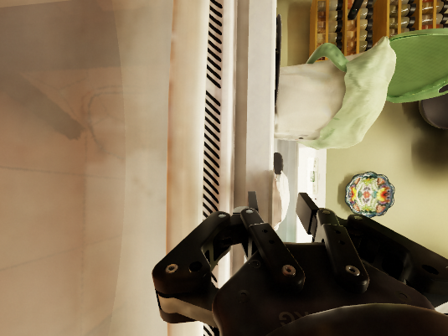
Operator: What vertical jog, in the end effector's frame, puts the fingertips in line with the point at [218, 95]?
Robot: Up by 9.5 cm.
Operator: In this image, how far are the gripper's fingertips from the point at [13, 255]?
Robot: ~36.4 cm.
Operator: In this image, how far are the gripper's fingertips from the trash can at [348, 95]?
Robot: ~31.2 cm.
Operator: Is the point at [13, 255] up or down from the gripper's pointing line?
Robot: Down.
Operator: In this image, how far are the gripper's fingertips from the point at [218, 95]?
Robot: ~14.7 cm.
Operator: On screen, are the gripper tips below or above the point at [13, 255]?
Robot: Above.
